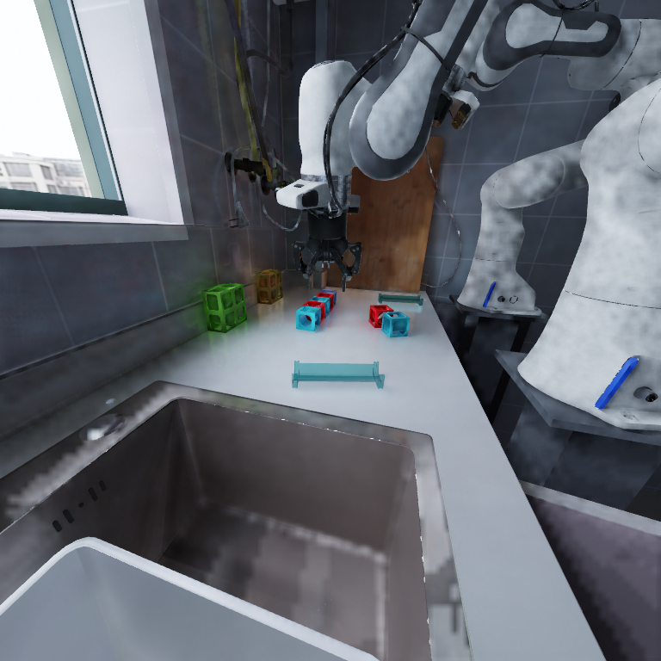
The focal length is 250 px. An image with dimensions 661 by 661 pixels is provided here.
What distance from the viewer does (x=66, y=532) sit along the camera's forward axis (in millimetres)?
228

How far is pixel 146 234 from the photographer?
402mm

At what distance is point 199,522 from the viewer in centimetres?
38.0

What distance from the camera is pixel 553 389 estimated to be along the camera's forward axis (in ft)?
1.146

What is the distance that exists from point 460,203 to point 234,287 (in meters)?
0.829

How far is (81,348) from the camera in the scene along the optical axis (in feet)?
1.080

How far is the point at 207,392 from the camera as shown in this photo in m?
0.347

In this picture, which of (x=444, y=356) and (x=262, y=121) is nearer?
(x=444, y=356)

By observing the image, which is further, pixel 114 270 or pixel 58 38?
pixel 58 38

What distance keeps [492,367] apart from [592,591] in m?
0.590

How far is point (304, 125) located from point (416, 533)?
516 millimetres

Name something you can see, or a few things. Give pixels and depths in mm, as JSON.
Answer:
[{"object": "long yellow strip", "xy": [238, 77], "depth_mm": 522}, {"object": "turquoise cube", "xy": [310, 310], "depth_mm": 585}, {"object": "translucent teal holder", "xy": [316, 368], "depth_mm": 395}, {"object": "green block", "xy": [224, 303], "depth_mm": 528}]

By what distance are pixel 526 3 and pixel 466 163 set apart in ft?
1.179

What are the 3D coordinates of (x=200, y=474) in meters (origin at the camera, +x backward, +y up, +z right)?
(-0.389, -0.228, -0.206)

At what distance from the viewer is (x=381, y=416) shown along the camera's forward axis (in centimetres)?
31.8

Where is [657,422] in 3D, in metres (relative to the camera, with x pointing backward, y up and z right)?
(-0.297, -0.111, 0.395)

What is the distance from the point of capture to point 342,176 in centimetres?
40.0
